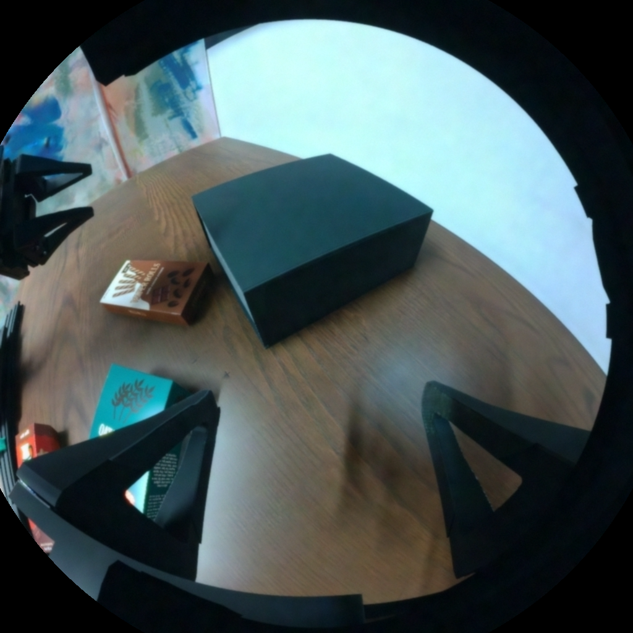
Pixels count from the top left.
Operator: Check: the brown wafer roll box located at column 166, row 289 lies to the left of the end effector? True or false?
Robot: true
Operator: How far ahead of the fingertips is the dark container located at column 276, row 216, measured along the gripper's pointing direction (inches)? Tell me briefly.
Robot: 5.9 inches along the approach axis.
Operator: How far in the gripper's pointing direction does the brown wafer roll box located at column 166, row 289 lie beyond the fingertips (inches)? Tell me briefly.
Robot: I'd say 6.4 inches.
Operator: How far away is the spot at pixel column 538, row 412 from the hand's fingertips (inches)? Tell me briefly.
Robot: 10.1 inches from the fingertips.
Operator: Are my fingertips within 3 inches of the spot at pixel column 481, row 365? True or false?
Robot: false
